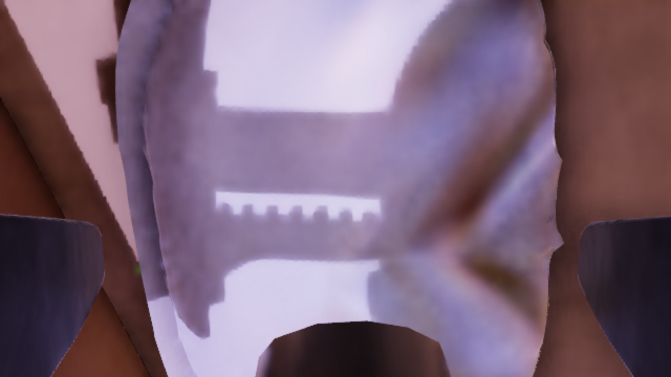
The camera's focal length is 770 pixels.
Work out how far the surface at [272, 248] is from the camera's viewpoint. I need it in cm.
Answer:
12
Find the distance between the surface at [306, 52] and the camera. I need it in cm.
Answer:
12
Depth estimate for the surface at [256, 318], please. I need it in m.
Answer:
0.13
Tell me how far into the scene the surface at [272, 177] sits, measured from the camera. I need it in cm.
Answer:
12
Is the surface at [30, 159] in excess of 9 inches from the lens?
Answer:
No.
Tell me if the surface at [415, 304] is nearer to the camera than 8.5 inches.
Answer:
Yes.
